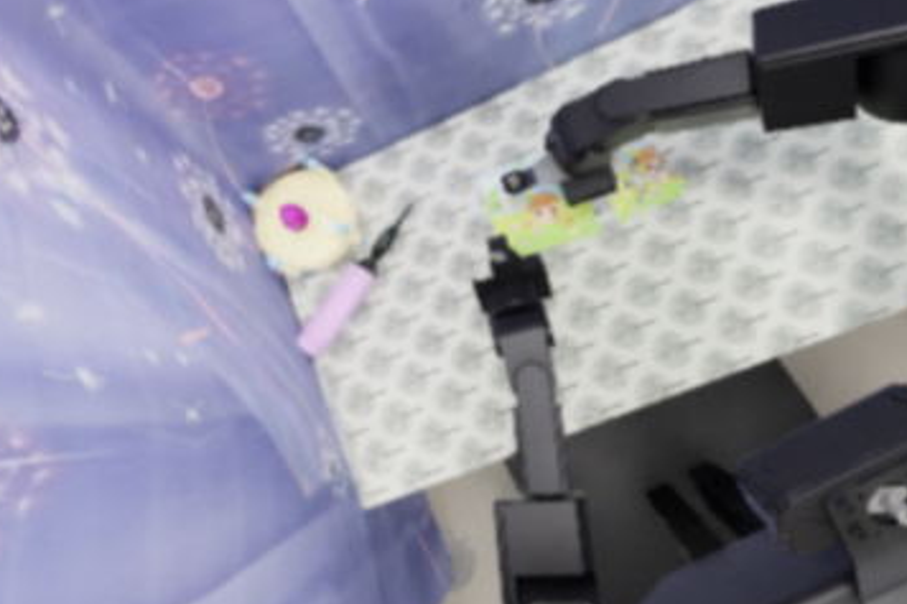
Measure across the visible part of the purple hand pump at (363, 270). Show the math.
Physical size ≈ 27.7 cm
Edge pixels: (306, 351), (411, 204)
Apparent size = √((411 − 306)² + (351 − 204)²) = 181 px
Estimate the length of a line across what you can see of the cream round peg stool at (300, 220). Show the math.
Physical size ≈ 16.3 cm
Edge pixels: (260, 243), (348, 195)
Apparent size = √((348 − 260)² + (243 − 195)²) = 100 px
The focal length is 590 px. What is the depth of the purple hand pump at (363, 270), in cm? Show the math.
Depth = focal length × physical size ÷ apparent size = 590 × 27.7 ÷ 181 = 90.3 cm
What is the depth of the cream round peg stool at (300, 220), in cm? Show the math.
Depth = focal length × physical size ÷ apparent size = 590 × 16.3 ÷ 100 = 96.2 cm
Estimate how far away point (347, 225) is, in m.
0.901
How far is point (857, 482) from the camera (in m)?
0.251
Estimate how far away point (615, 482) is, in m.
1.244
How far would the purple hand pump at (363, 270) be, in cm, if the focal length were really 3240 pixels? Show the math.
Depth = focal length × physical size ÷ apparent size = 3240 × 27.7 ÷ 181 = 495.8 cm
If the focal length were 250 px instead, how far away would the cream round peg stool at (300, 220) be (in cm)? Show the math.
Depth = focal length × physical size ÷ apparent size = 250 × 16.3 ÷ 100 = 40.8 cm
